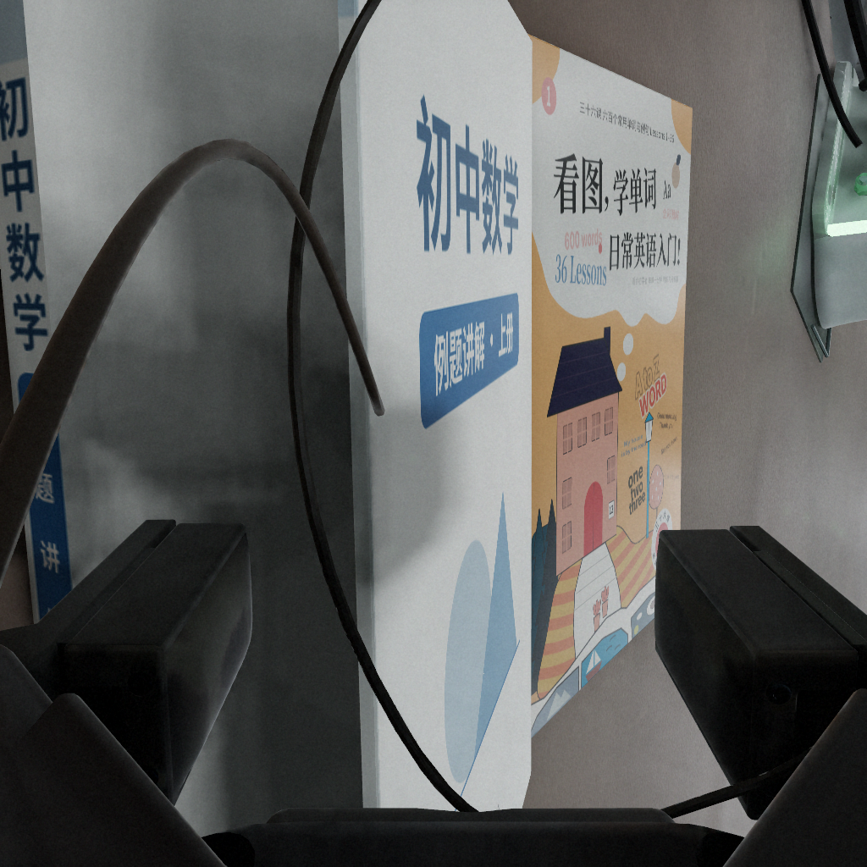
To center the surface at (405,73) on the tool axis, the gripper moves 0.7 centimetres left and 7.8 centimetres up.
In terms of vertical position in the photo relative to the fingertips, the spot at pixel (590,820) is further down.
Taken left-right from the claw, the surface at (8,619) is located 7.7 centimetres left.
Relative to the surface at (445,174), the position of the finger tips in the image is lower.
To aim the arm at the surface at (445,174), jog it 0.1 centimetres left and 6.5 centimetres up.
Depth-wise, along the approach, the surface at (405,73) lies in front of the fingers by 0.5 centimetres.
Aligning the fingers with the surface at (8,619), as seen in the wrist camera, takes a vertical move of 1.3 centimetres down.
